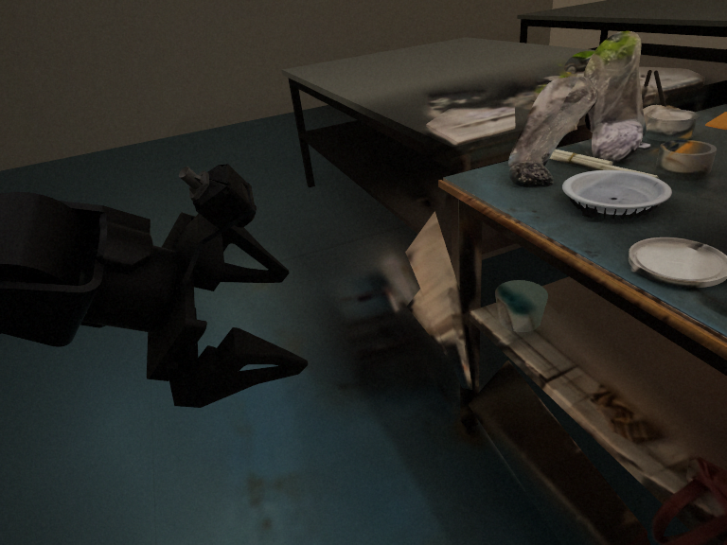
Prompt: Is distance camera to the spot at x=698, y=281 smaller than 100cm? Yes or no?
Response: Yes.

Prompt: In this picture, how far from the camera is the plastic bag @ x=613, y=125? No need to be exact.
Response: 99cm.

Prompt: Of the two, the white bucket lid @ x=664, y=254 and the tape roll @ x=679, y=156, which is closest to the camera?
Response: The white bucket lid.

Prompt: The spot at x=192, y=370 and the spot at x=254, y=253: which is further from the camera?
Response: The spot at x=254, y=253.

Prompt: what is distance of the spot at x=186, y=368 to the camera
No need to be exact.
Response: 32cm.

Prompt: Along the viewing direction, how far away is the spot at x=285, y=367? No need to be exact.
Response: 34cm.

Prompt: Say the depth of the spot at x=137, y=319. No need to be exact.
Response: 30cm.

Prompt: How far does the spot at x=230, y=378 lie from the point of view of this shot? No need to be exact.
Response: 33cm.

